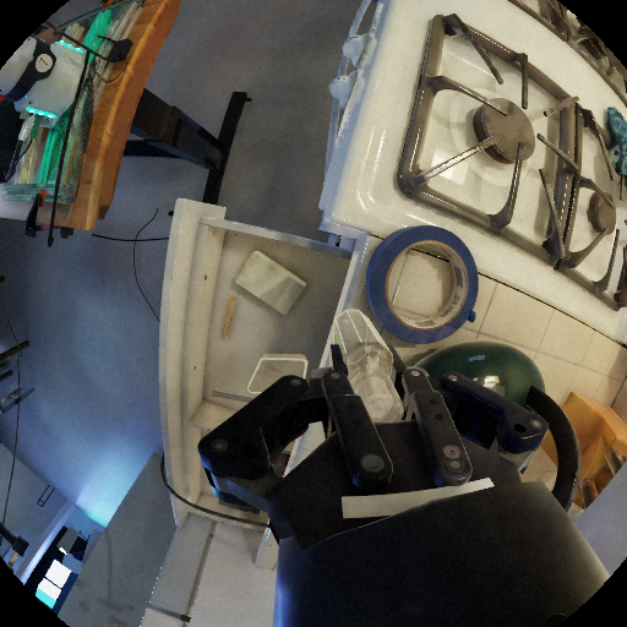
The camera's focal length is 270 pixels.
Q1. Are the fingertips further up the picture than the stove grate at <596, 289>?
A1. No.

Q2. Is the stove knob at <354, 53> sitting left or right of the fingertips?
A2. Right.

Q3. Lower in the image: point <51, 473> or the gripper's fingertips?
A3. Point <51, 473>.

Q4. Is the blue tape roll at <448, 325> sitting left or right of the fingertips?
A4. Right.

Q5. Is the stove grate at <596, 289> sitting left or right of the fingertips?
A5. Right.

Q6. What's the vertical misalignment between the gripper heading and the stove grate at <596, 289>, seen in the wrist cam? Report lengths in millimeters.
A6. Up by 39 millimetres.

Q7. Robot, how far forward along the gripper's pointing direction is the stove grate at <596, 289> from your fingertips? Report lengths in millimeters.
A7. 88 millimetres.

